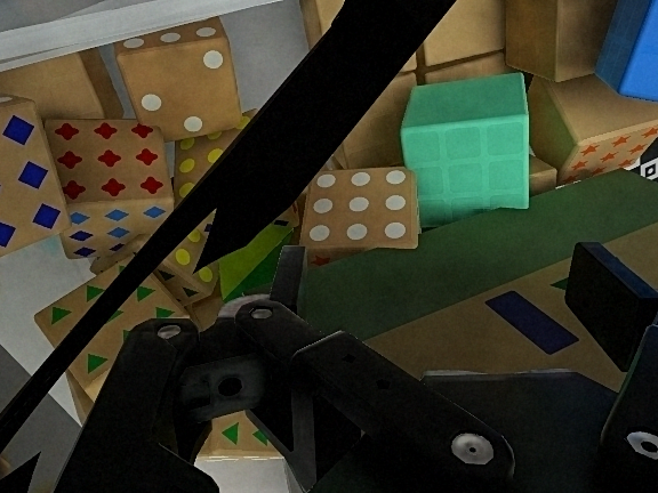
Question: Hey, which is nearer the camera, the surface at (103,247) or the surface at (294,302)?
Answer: The surface at (294,302)

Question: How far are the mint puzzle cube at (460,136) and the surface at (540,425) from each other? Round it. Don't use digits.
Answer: Eighteen centimetres

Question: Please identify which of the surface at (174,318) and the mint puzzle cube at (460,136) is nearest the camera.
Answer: The surface at (174,318)

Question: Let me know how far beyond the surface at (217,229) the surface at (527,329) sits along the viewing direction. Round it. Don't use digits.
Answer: Seventeen centimetres

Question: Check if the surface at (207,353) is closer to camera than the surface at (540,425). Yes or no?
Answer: No

